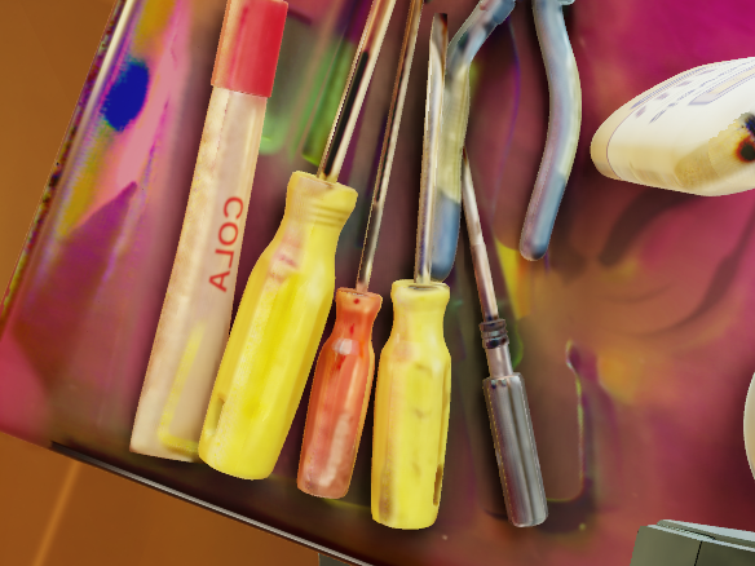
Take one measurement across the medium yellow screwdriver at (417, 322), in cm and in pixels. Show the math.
Real size ≈ 18.8 cm
Edge pixels: (402, 528), (442, 13)
Size in the image = √((442 - 402)² + (528 - 13)²) = 517 px
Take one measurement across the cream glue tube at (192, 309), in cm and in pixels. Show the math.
Real size ≈ 14.1 cm
Edge pixels: (167, 458), (231, 90)
Size in the image = √((231 - 167)² + (458 - 90)²) = 374 px
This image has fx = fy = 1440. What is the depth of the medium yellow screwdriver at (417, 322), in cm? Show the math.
Depth = focal length × real size / size in the image = 1440 × 18.8 / 517 = 52.4 cm
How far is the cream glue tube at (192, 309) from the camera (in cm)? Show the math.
Depth = focal length × real size / size in the image = 1440 × 14.1 / 374 = 54.3 cm
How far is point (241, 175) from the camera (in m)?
0.520
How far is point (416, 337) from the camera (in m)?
0.525
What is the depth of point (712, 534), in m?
0.107
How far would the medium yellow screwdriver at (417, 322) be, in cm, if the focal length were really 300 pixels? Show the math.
Depth = focal length × real size / size in the image = 300 × 18.8 / 517 = 10.9 cm
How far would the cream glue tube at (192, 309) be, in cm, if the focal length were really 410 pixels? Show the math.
Depth = focal length × real size / size in the image = 410 × 14.1 / 374 = 15.5 cm
